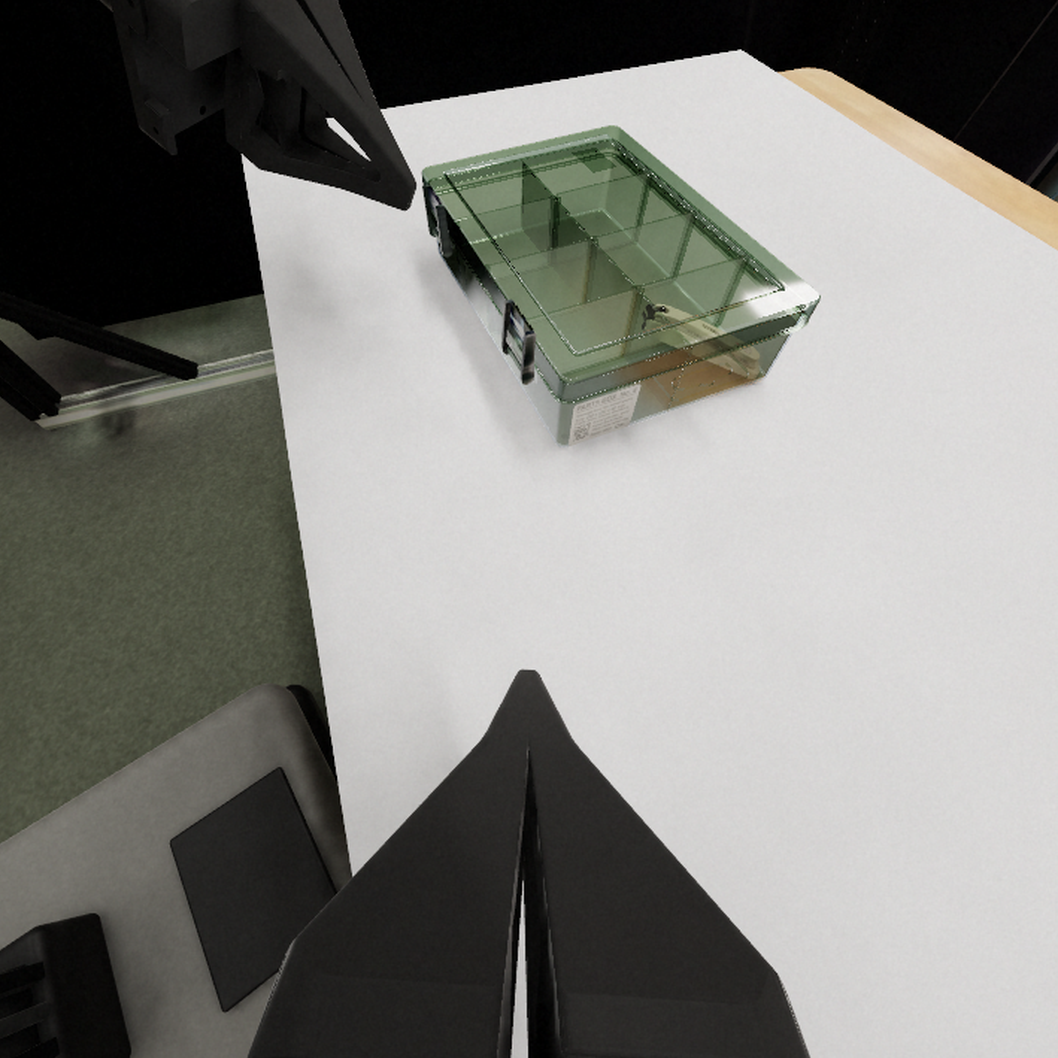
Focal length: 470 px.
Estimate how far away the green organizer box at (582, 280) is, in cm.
25.0
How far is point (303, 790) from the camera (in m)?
0.62
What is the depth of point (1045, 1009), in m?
0.14
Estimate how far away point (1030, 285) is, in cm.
29.4
